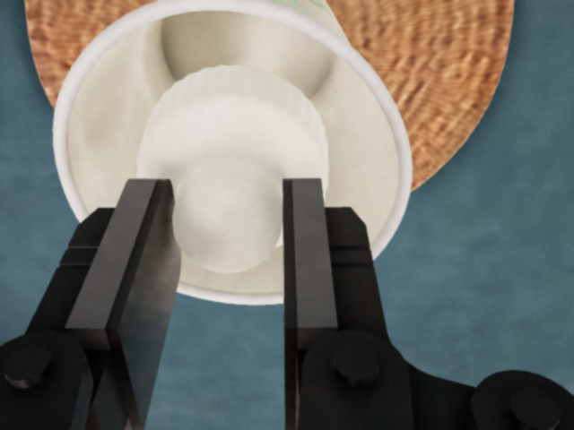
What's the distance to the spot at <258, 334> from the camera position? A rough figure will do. 11 inches
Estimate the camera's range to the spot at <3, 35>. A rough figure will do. 8 inches
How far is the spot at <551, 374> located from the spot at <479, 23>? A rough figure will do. 8 inches
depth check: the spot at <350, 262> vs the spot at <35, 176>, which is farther the spot at <35, 176>
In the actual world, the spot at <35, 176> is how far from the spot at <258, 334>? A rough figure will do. 5 inches
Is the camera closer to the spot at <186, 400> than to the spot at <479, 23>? no
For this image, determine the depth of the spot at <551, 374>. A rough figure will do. 12 inches
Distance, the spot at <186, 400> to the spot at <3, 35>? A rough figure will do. 8 inches
